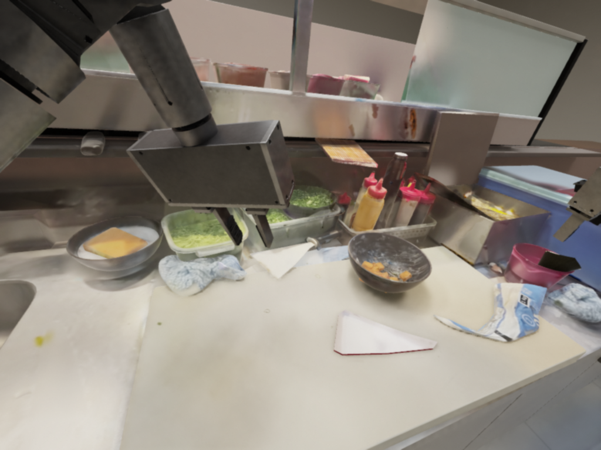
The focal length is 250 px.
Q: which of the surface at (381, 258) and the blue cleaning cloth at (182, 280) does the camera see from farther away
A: the surface at (381, 258)
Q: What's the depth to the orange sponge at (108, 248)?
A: 524 mm
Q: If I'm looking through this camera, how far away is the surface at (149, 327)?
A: 403 mm
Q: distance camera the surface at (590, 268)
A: 654 mm
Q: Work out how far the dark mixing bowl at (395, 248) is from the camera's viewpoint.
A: 597 mm
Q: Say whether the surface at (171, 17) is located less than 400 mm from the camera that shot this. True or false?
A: true
